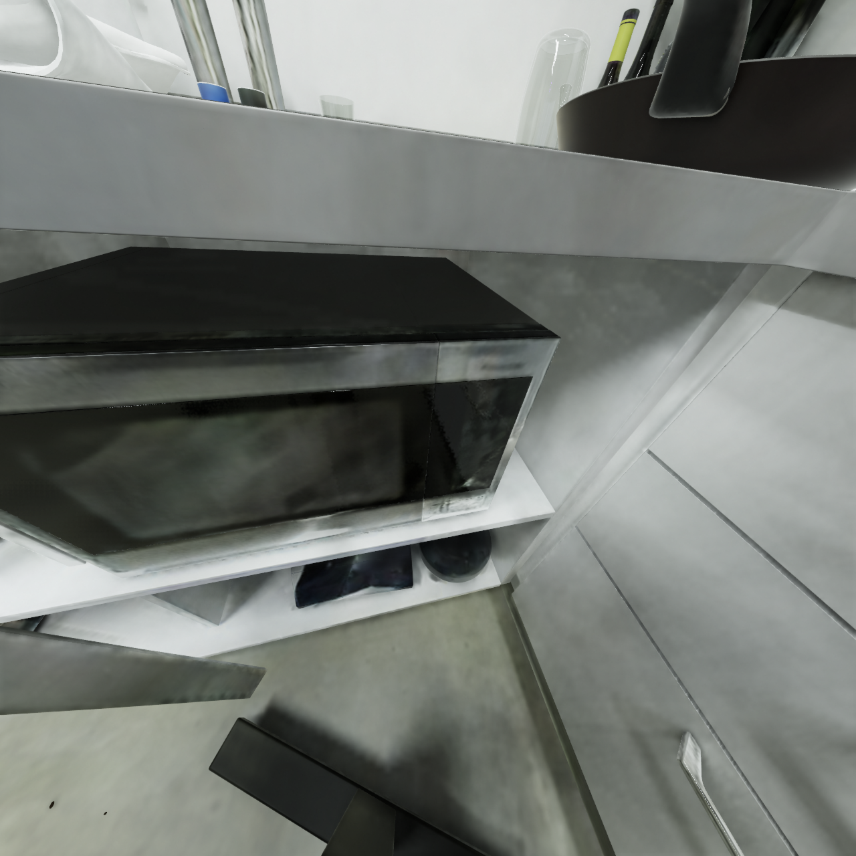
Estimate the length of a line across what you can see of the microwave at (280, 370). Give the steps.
Actual size ~ 43.9 cm
Opposite edges: (280, 251), (280, 548)
Size in pixels = 548 - 251 = 297 px
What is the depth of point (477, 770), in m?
0.55
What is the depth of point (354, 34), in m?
0.53
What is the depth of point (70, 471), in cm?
21.4
